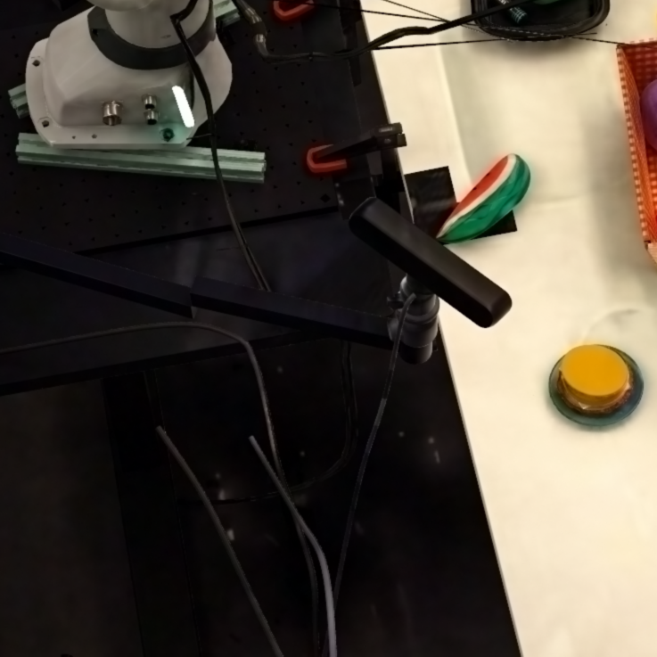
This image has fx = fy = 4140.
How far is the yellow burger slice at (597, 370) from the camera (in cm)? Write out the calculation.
Actual size ~ 6.9 cm
Edge pixels: (561, 370), (627, 370)
Size in pixels = 627 - 561 = 66 px
Depth = focal length * actual size / size in pixels = 4140 * 6.9 / 66 = 432.8 cm
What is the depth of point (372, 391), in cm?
525.1
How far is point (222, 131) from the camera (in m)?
4.536
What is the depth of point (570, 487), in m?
4.314
